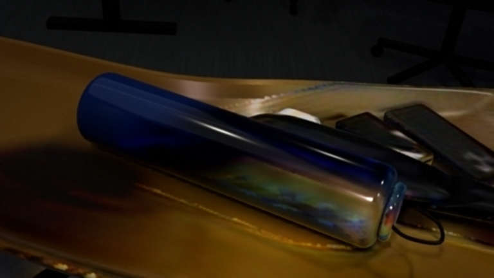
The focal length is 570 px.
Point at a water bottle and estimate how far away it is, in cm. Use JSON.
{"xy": [193, 134], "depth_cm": 60.3}
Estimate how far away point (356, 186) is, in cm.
54.5
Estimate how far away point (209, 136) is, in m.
0.598
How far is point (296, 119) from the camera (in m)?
0.704
